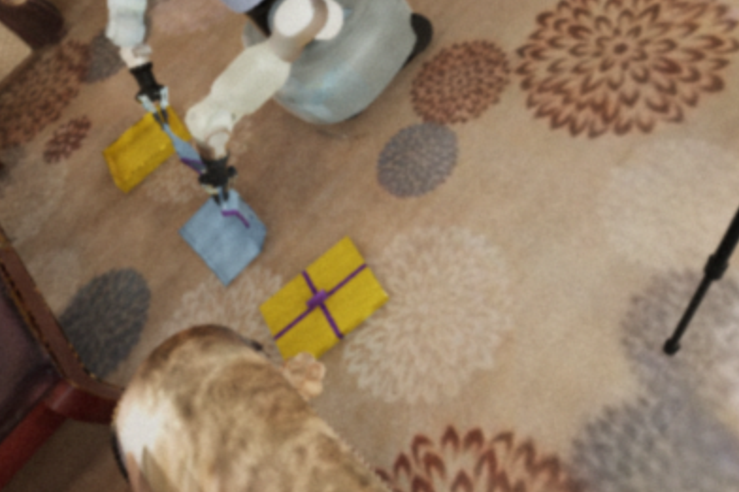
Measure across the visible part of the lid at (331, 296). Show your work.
True size: about 30.4 cm
Endpoints: (275, 342), (369, 267)
Size in the image = sqrt((369 - 275)^2 + (342 - 267)^2) = 120 px
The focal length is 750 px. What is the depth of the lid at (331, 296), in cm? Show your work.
Distance = focal length * true size / size in the image = 750 * 30.4 / 120 = 190.0 cm
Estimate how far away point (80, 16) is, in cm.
337.9
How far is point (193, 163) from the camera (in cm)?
211.3
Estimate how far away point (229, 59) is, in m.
2.719
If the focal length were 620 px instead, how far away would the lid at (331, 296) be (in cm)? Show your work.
Distance = focal length * true size / size in the image = 620 * 30.4 / 120 = 157.1 cm
